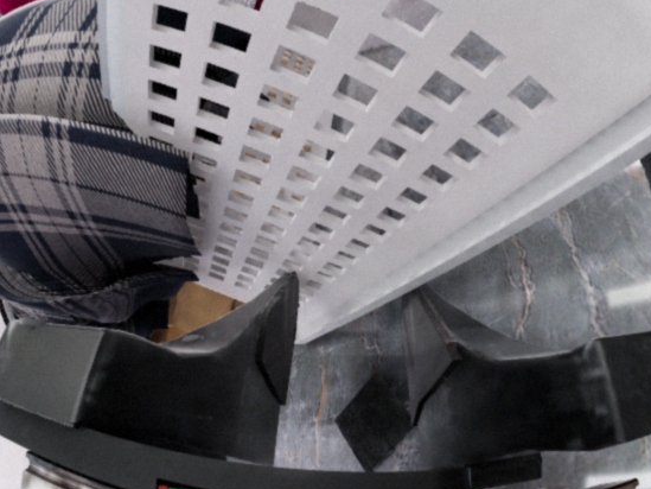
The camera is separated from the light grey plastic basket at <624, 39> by 4 centimetres.
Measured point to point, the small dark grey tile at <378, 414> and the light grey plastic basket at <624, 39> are 17 centimetres apart.
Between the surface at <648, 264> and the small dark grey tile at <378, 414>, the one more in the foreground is the surface at <648, 264>.
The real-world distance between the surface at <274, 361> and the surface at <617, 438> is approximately 10 centimetres.
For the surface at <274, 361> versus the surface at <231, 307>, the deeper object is the surface at <231, 307>.
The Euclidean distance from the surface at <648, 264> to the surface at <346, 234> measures 12 centimetres.
